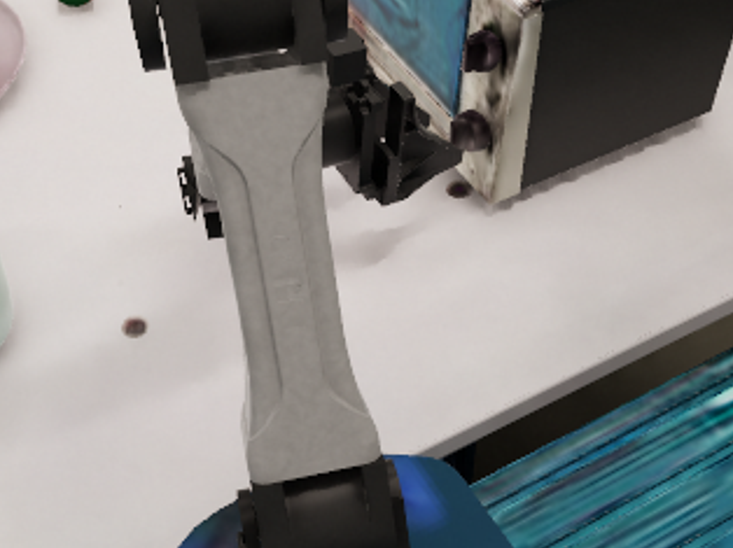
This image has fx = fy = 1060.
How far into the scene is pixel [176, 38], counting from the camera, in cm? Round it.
44 centimeters.

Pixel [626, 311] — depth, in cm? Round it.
84 centimeters.

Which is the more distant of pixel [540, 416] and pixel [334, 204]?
Pixel [540, 416].

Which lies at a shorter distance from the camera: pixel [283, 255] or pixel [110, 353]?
Pixel [283, 255].

